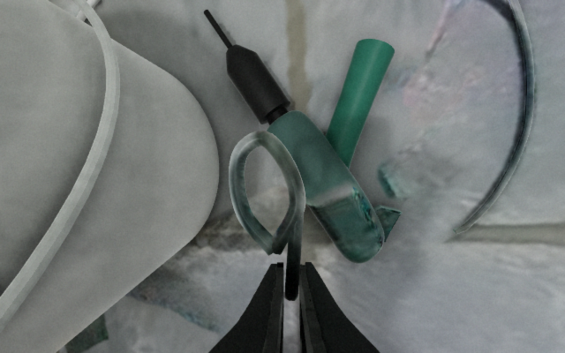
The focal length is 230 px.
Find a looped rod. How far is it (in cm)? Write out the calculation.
Position in the image: (292, 235)
Edge pixels: (242, 226), (305, 205)
Apparent span = √((305 - 242)² + (226 - 205)²) = 66 px
Physical span ≈ 2.7 cm
Distance from the camera = focal length × physical span / apparent span = 230 × 2.7 / 66 = 9.4 cm
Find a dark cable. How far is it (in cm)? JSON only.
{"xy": [528, 118], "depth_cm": 22.2}
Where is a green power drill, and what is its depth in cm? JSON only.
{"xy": [332, 161], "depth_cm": 21.2}
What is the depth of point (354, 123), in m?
0.219
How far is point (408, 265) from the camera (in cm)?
26.1
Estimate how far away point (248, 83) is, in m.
0.218
